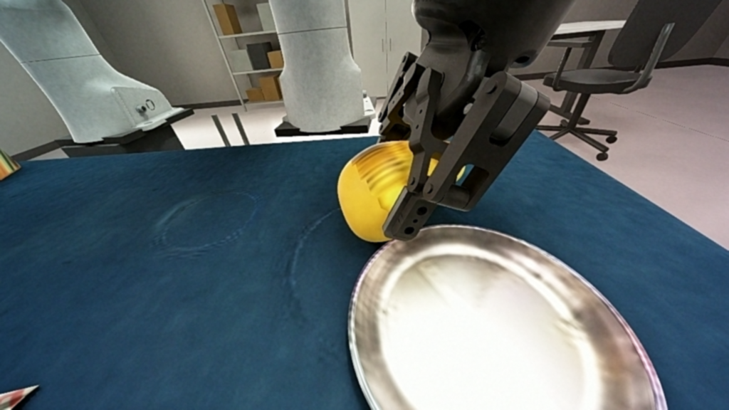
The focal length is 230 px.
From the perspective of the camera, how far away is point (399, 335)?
13.2cm

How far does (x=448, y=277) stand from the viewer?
159mm

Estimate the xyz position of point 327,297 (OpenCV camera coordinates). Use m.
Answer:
(-0.025, 0.063, 0.156)

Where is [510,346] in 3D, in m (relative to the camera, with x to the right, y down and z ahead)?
(0.078, 0.075, 0.123)

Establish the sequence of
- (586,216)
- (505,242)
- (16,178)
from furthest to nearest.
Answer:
(16,178) → (586,216) → (505,242)

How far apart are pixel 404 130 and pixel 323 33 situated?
242mm

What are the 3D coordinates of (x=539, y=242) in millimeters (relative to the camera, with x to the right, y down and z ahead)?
(135, 29, 178)

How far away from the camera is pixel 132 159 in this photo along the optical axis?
15.49 inches

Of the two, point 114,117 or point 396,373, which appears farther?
point 114,117

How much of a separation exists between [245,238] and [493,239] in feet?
0.681

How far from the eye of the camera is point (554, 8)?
9.9cm

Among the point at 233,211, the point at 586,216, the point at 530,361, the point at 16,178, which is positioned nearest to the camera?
the point at 530,361

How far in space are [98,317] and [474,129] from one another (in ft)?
0.858

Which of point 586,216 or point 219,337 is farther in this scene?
point 586,216

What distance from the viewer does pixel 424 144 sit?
12.4 cm

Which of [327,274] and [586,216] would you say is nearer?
[327,274]

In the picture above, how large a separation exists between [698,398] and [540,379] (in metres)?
0.063

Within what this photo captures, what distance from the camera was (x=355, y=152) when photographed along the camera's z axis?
336mm

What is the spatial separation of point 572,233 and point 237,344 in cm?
25.1

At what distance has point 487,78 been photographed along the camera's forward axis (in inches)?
4.09

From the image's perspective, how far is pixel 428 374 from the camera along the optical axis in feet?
0.382

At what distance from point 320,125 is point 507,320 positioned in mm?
365

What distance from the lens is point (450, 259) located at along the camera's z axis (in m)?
0.171
